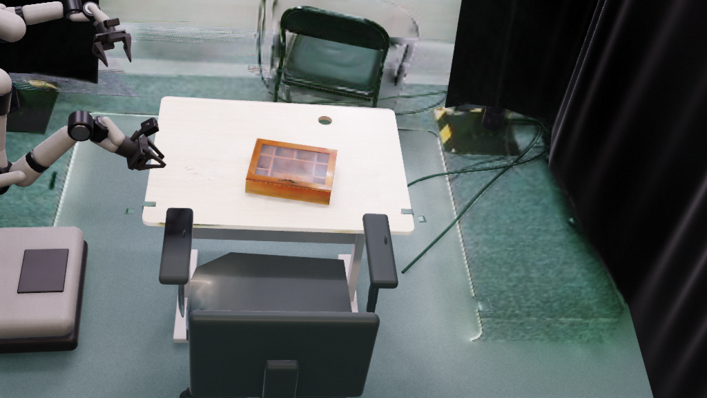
In camera coordinates, the brown wooden compartment box located at column 284, row 168 has a depth of 8 feet.
The depth of the black folding chair located at column 330, row 41 exceeds that of pixel column 41, row 159 by 5 feet.
Pixel column 76, row 327 sits 9 feet from the camera.
The distance between the camera and pixel column 8, row 273 comes out to 9 feet.
Pixel column 330, row 155 has a depth from the camera of 8 feet.
Depth comparison of pixel column 79, row 124 and pixel column 318, row 70: the farther is pixel column 318, row 70.
